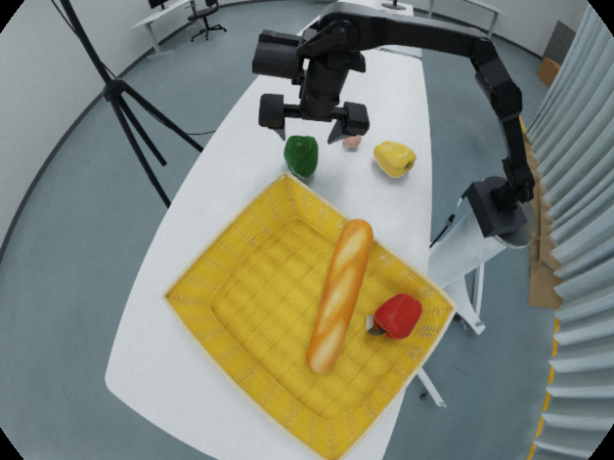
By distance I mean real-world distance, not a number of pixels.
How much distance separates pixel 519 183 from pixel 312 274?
0.482m

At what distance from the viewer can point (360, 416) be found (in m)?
0.310

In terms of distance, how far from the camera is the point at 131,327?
425 mm

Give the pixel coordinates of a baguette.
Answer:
(344,298)

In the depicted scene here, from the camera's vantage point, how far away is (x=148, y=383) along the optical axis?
372 millimetres

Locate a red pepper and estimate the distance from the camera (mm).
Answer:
[393, 317], 336 mm

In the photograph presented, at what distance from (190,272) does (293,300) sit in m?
0.188

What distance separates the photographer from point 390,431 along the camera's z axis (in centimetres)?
32.1

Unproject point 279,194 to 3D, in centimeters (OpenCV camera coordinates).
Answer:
(-5.3, -6.6, 46.8)

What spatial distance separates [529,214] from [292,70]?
0.764m

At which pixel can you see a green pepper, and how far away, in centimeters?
[298, 164], 50.7 centimeters

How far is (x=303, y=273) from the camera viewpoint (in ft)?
1.475

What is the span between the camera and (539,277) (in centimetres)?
114.2

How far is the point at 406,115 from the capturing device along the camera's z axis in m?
0.645

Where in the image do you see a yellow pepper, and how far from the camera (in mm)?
[403,161], 486 mm

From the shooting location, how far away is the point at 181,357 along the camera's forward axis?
39.8 cm

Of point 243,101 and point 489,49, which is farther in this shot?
point 243,101

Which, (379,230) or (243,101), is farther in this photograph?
(243,101)

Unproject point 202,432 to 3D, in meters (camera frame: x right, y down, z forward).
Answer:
(-0.194, 0.378, 0.331)

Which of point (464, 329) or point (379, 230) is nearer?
point (379, 230)

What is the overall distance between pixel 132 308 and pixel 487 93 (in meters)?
0.771
